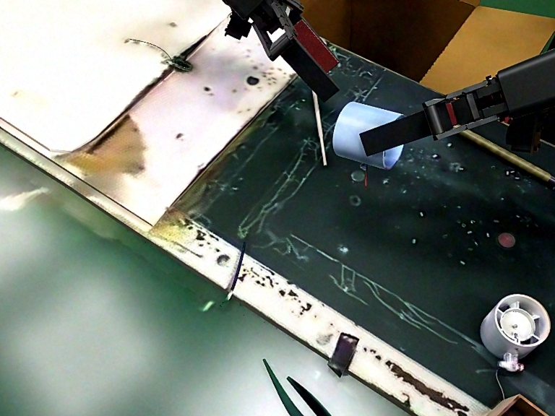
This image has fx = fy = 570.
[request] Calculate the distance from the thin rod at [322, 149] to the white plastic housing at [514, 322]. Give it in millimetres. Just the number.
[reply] 318
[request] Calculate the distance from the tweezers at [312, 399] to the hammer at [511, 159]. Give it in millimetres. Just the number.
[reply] 392
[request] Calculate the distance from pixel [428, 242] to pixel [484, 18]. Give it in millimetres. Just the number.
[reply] 889
